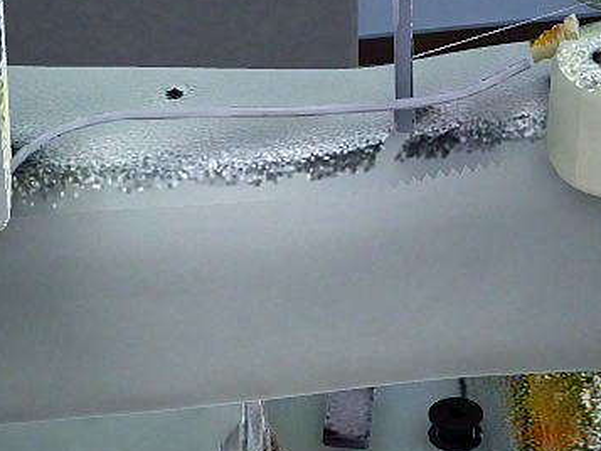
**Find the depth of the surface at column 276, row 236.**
0.949 m.

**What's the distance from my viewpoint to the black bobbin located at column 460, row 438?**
1.192 m.

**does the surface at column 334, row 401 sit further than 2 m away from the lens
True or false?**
False.

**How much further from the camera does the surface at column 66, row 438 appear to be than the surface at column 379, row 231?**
0.171 m.

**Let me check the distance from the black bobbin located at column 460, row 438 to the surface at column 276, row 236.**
0.258 m.

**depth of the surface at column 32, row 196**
0.947 m.

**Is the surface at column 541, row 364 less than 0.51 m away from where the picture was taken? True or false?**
False.

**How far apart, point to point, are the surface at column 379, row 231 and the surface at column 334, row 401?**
0.261 m.

